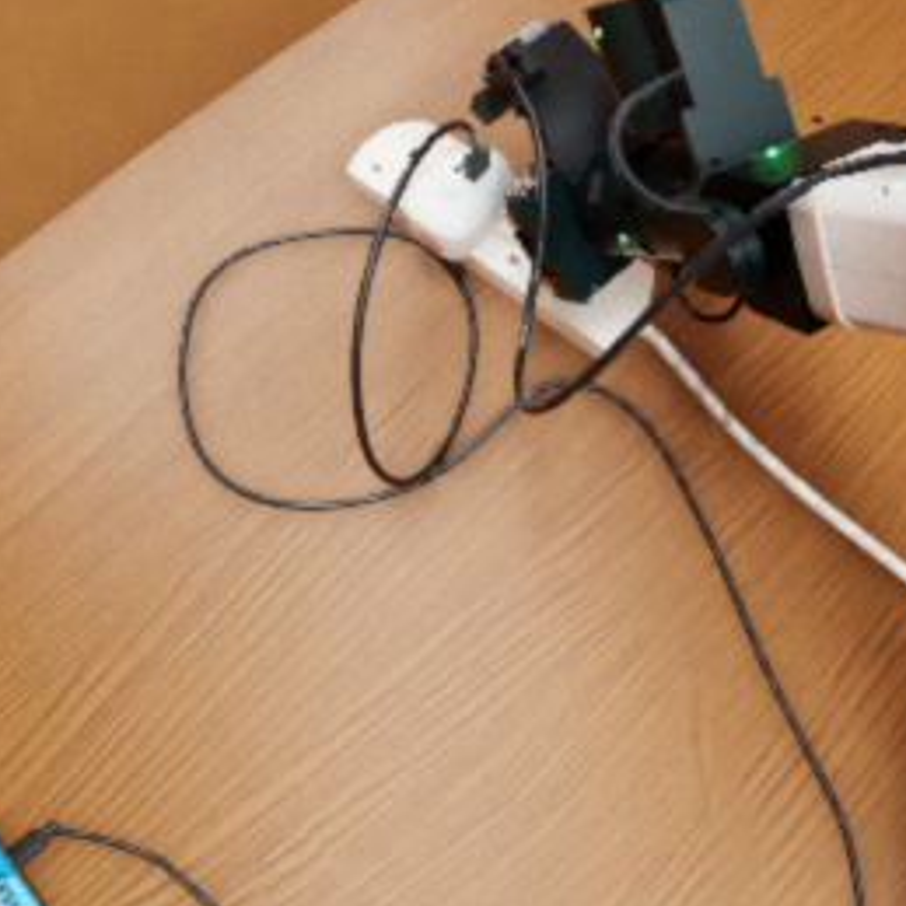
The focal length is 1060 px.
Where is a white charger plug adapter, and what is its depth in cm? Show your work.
Pixel: (456, 232)
Edges: (419, 241), (503, 157)
Span in pixels = √((503 − 419)² + (241 − 157)²) = 119 px
Real span ≈ 6.9 cm
Distance = focal length × real span / span in pixels = 1060 × 6.9 / 119 = 61.5 cm
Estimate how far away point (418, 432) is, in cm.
59.8
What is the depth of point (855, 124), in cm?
36.0
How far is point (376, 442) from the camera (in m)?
0.599
